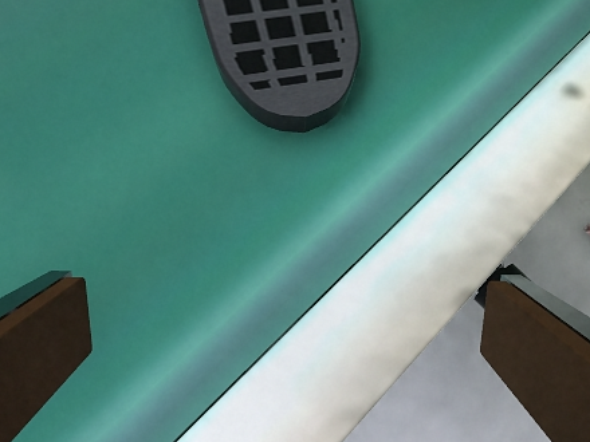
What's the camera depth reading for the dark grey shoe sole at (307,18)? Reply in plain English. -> It's 0.169 m away.
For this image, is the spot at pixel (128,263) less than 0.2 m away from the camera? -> Yes.
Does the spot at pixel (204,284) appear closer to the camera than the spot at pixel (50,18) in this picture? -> Yes.
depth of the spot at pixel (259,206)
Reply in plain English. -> Estimated at 0.156 m.
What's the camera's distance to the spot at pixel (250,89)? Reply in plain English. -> Looks like 0.158 m.
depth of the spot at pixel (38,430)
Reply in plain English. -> The depth is 0.130 m.
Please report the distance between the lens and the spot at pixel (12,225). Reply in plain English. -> Somewhere near 0.151 m.
